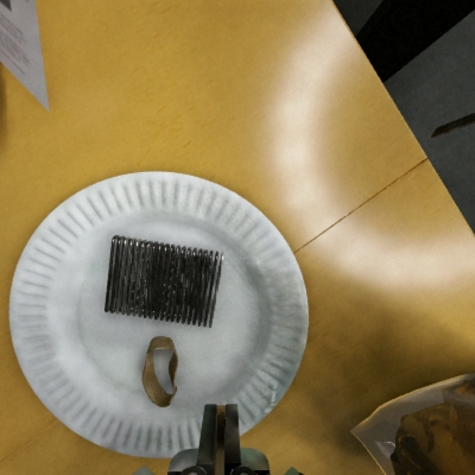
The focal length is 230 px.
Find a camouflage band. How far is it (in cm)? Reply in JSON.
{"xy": [162, 342], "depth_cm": 17.8}
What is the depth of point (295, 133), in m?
0.174
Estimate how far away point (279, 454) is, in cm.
20.5
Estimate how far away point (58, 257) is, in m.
0.172
